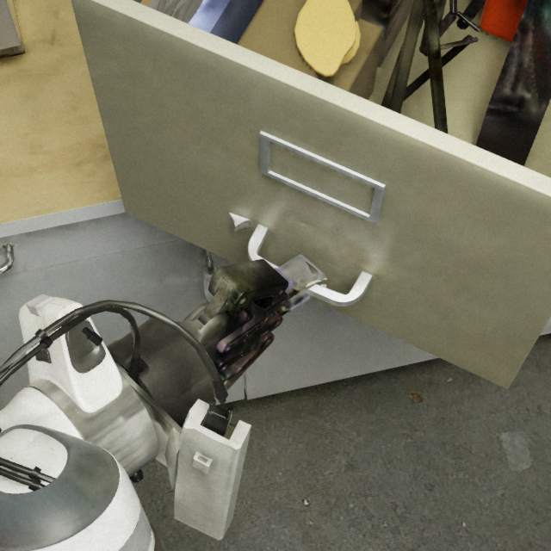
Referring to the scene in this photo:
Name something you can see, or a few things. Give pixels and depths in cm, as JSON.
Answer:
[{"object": "small tripod", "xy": [399, 93], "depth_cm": 88.8}]

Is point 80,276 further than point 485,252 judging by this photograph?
Yes

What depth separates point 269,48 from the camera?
0.904 m

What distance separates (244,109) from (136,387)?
191mm

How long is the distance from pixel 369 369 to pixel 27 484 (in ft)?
4.212

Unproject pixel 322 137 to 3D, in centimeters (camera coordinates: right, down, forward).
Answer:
(2.9, -8.5, 72.9)

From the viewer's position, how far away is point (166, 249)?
1.320m

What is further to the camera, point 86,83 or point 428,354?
point 428,354

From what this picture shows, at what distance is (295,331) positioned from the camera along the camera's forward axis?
1650mm

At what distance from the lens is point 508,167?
0.671m

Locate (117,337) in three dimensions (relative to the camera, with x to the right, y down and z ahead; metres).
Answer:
(-0.204, 0.079, 1.524)

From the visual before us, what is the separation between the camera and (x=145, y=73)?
0.766m

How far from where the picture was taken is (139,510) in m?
0.671

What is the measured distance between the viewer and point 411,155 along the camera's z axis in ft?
2.288

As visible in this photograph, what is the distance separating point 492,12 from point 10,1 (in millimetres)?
481

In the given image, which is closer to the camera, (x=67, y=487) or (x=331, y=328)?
(x=67, y=487)

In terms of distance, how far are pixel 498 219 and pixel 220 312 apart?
20.0 centimetres

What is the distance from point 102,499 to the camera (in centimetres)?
64.0
